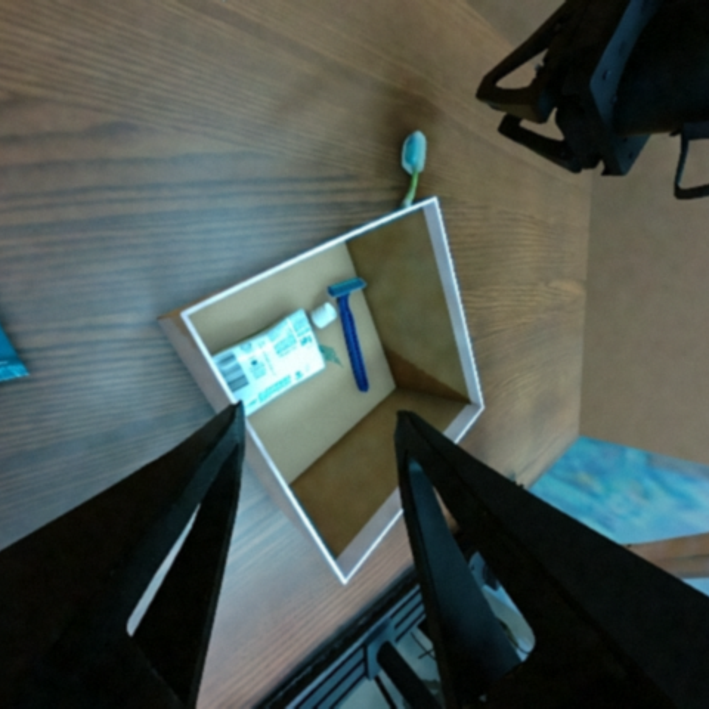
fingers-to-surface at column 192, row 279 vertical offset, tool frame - Up by 0.9 centimeters.
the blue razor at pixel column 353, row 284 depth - 26.7 centimeters.
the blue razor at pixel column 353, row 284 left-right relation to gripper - Right.
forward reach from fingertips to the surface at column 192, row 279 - 13.7 centimeters.
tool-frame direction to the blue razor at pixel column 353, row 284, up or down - Down.
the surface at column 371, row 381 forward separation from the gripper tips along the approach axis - 18.5 centimeters.
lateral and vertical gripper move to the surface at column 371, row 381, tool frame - Right by 5.6 centimeters and down by 11.9 centimeters.
